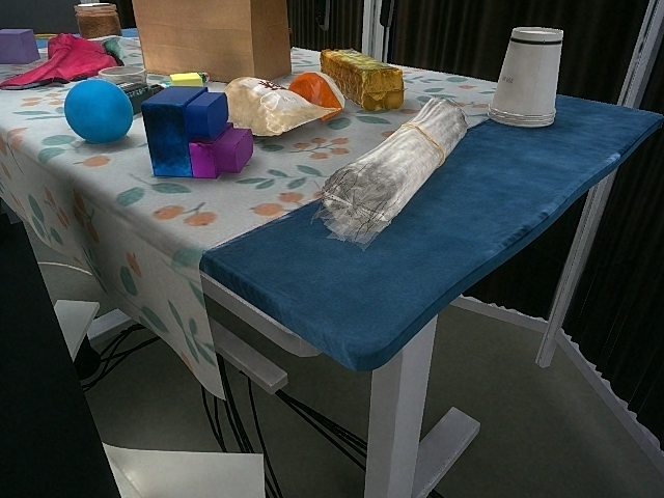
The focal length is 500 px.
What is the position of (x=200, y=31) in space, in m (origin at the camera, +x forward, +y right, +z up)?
(0.719, -0.190, 0.315)

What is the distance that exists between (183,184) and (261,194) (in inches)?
2.85

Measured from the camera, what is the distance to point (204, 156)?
0.420 m

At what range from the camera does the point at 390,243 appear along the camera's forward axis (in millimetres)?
341

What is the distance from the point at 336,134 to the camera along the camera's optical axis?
0.540 m

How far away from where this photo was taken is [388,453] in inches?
29.78

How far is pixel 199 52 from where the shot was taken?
741mm

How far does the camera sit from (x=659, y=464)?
883 millimetres

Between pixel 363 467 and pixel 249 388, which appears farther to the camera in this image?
pixel 249 388

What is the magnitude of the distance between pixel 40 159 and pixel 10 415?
23.7 centimetres

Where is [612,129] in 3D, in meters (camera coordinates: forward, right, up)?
(0.563, 0.319, 0.136)

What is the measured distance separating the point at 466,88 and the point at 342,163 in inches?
13.75

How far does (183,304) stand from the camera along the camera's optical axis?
1.193ft

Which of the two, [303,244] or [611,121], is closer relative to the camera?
[303,244]

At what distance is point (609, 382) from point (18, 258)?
1070 mm

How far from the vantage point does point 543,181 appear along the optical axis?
17.12 inches

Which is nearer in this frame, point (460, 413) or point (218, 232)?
point (218, 232)

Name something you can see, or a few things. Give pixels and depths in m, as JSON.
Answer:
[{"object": "pink cloth", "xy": [62, 55], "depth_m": 0.763}, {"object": "yellow-brown rectangular block", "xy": [348, 68], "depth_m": 0.641}, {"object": "white cup", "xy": [512, 105], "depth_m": 0.562}, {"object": "food bag", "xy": [289, 110], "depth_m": 0.507}, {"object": "blue ball", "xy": [100, 100], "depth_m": 0.469}, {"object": "blue purple block", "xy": [183, 138], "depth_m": 0.413}]
